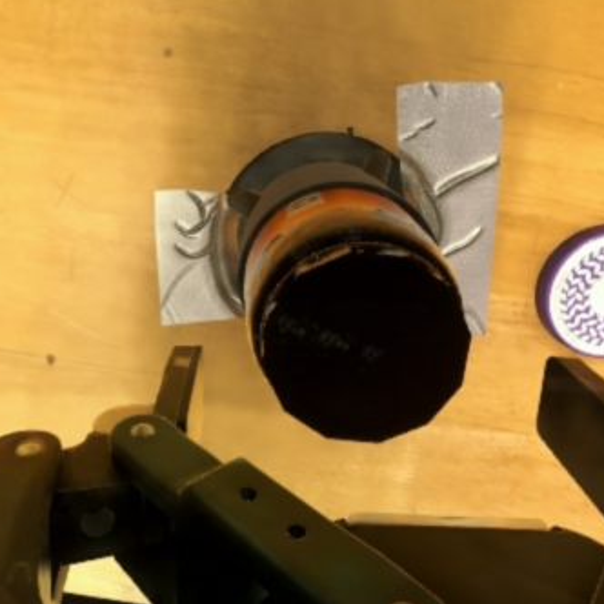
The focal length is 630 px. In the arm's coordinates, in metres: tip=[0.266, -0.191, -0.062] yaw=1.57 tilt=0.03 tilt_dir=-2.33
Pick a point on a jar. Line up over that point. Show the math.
Jar: pixel (346, 262)
Where the gripper would land: (350, 336)
Error right in the picture ≈ -0.002 m
Error up in the picture ≈ 0.023 m
Picture right, in the arm's axes = (cos(yaw), sin(yaw)) = (cos(1.57), sin(1.57)) = (0.001, 1.000)
Picture up, in the arm's axes = (-sin(yaw), cos(yaw)) = (-1.000, 0.001)
Move = error right * picture right + error up * picture up = -0.002 * (0.001, 1.000) + 0.023 * (-1.000, 0.001) = (-0.023, -0.002) m
New position = tip + move = (0.266, -0.191) + (-0.023, -0.002) = (0.243, -0.193) m
Length of the move = sqrt((-0.023)^2 + (-0.002)^2) = 0.023 m
Lined up to begin with (within 0.02 m)? 0.023 >= 0.02, so no
